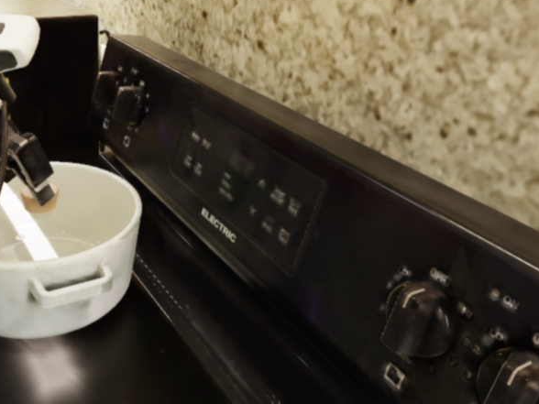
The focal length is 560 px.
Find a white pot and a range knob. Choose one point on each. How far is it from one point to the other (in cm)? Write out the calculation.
White pot: pixel (9, 308), depth: about 59.8 cm
Range knob: pixel (417, 305), depth: about 36.9 cm
Gap across the image: about 35.0 cm
Depth gap = 59.8 - 36.9 = 22.9 cm
Straight-line distance = sqrt(gap across the image^2 + depth gap^2) = sqrt(35.0^2 + 22.9^2) = 41.8 cm
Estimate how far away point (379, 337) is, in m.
0.420
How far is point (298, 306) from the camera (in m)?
0.489
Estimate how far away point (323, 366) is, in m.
0.518
